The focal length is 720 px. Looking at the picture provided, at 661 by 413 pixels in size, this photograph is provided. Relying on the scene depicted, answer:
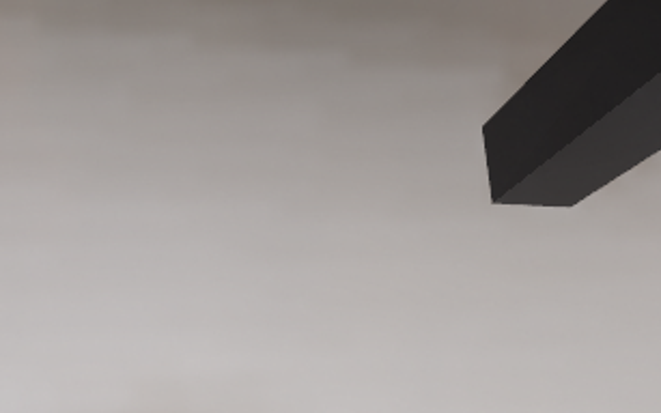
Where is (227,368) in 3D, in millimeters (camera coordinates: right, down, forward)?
(-37, 58, 247)

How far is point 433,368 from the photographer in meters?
0.27

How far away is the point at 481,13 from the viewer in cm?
34.3

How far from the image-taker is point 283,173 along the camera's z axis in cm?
28.4

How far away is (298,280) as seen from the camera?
26.8cm

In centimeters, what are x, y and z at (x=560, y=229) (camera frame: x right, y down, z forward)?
(9.1, 1.1, 31.1)

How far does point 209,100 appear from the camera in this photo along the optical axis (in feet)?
0.94

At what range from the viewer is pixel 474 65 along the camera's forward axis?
331mm

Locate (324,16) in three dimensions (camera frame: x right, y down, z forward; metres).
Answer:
(-0.005, -0.079, 0.319)

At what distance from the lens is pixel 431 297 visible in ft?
0.92

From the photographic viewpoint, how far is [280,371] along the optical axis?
253 mm

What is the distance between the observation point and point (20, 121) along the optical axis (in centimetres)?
26.0
